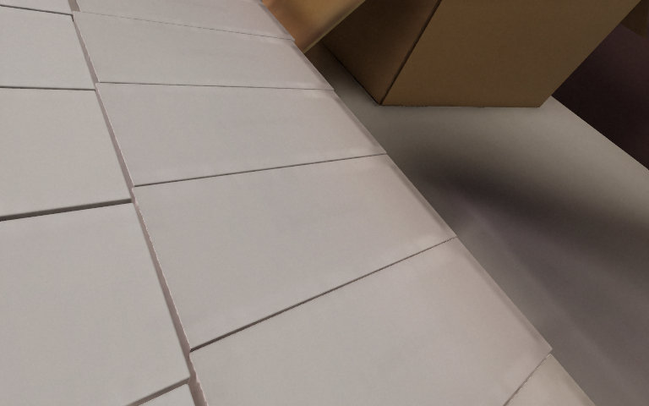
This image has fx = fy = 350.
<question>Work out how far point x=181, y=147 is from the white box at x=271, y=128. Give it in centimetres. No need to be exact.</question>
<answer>4 centimeters</answer>
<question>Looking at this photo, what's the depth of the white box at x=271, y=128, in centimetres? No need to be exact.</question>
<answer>13 centimeters</answer>
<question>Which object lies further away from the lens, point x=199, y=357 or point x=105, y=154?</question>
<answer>Point x=105, y=154</answer>
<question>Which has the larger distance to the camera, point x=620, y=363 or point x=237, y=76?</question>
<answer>Point x=620, y=363</answer>
